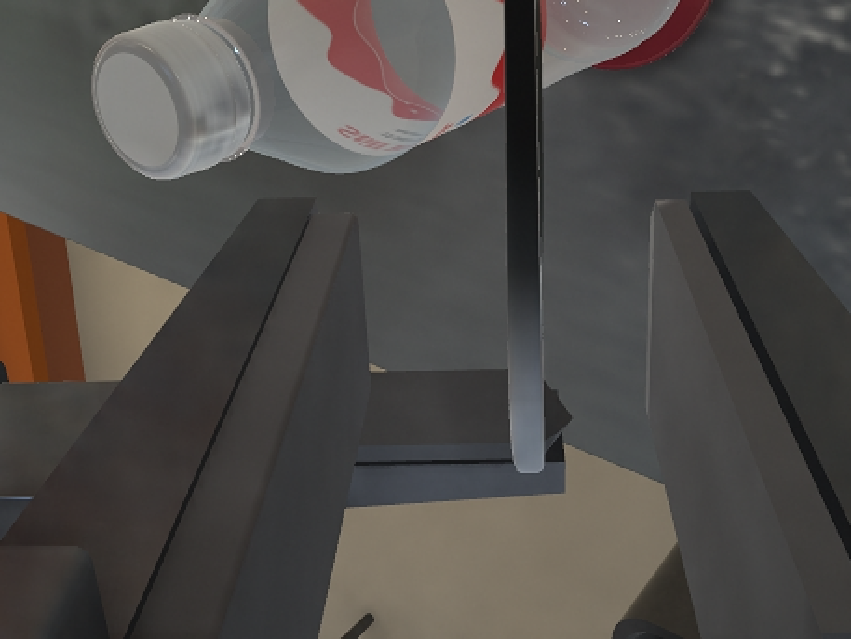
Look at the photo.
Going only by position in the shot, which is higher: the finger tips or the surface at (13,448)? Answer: The finger tips
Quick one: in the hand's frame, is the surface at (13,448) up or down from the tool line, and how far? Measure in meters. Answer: 0.035 metres down
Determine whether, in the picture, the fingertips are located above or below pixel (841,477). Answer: Above
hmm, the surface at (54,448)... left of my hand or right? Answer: Left
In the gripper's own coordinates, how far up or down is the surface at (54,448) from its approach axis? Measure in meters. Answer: 0.035 metres down
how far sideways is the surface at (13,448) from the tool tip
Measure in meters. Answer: 0.055 metres left
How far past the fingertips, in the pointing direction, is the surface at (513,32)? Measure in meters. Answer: 0.011 metres
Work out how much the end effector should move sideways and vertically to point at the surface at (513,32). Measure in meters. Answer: 0.001 metres right, 0.017 metres up
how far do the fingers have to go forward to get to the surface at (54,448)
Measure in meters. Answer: 0.032 metres
